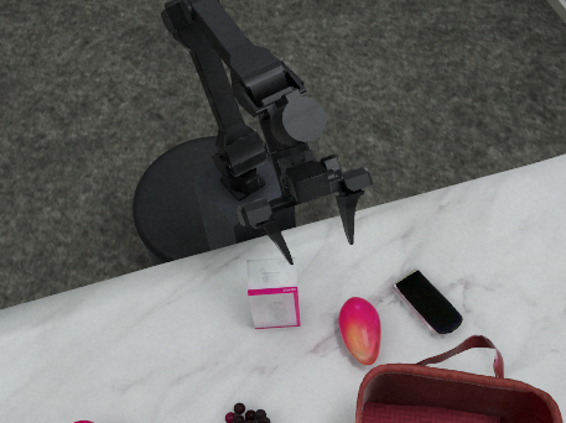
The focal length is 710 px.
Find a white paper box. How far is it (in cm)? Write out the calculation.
Position in the image: (275, 291)
Edges: (247, 295), (298, 291)
Span in pixels = sqrt((298 - 247)**2 + (295 - 291)**2) = 51 px
Actual span ~ 7.8 cm
Distance = focal length * actual span / span in pixels = 710 * 7.8 / 51 = 108.6 cm
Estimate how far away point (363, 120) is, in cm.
236.4
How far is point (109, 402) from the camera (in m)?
1.14
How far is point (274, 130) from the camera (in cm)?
92.8
